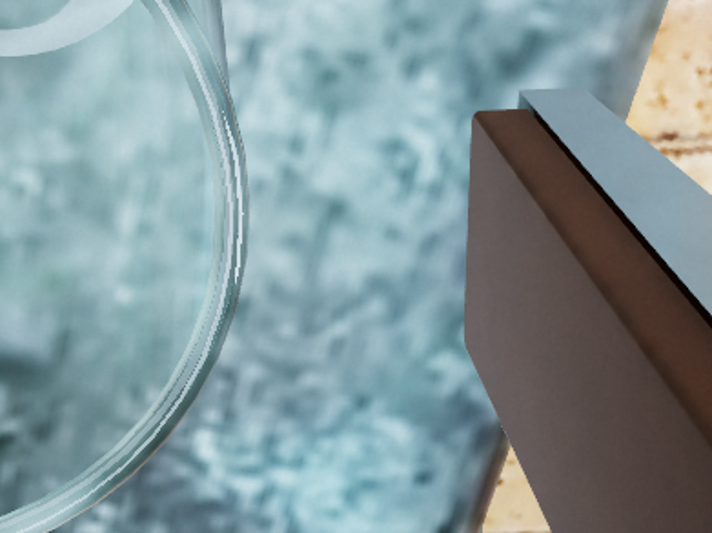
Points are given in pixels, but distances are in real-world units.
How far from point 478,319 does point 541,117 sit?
0.012 meters

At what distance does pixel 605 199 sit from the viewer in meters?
0.068

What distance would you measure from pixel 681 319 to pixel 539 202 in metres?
0.013

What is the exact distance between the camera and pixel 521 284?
0.073 meters

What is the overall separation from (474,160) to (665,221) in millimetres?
19

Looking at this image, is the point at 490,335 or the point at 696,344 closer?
the point at 696,344

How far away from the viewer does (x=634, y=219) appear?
0.065m

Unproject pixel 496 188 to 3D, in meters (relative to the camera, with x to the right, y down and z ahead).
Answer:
(0.007, -0.004, 0.077)

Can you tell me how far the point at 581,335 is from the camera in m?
0.063

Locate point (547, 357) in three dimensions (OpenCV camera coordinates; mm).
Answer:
(9, 4, 69)

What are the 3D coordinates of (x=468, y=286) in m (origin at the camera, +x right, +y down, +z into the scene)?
(0.007, 0.001, 0.085)

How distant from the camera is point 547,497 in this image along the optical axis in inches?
2.75

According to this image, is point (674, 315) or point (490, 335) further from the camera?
point (490, 335)

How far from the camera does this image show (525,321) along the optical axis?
0.072 meters

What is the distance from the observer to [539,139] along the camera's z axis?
7.7cm

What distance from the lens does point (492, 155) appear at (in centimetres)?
7.7

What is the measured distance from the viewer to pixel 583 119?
7.8cm
